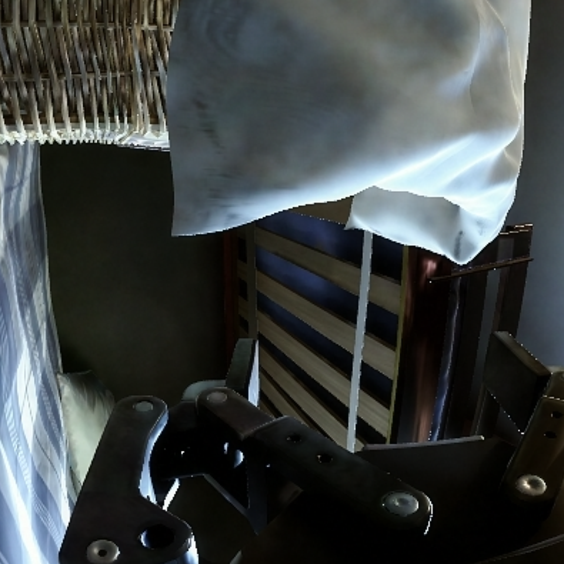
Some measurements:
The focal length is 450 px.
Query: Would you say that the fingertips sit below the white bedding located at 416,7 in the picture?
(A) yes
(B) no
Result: A
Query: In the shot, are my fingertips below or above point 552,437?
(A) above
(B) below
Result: A
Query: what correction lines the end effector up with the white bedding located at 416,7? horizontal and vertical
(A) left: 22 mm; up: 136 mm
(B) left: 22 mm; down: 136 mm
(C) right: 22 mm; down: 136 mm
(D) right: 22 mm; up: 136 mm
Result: D
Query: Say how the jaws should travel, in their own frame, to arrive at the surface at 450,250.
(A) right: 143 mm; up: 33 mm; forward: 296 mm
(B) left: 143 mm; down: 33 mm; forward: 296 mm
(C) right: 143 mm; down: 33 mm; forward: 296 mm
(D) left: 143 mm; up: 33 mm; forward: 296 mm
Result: C
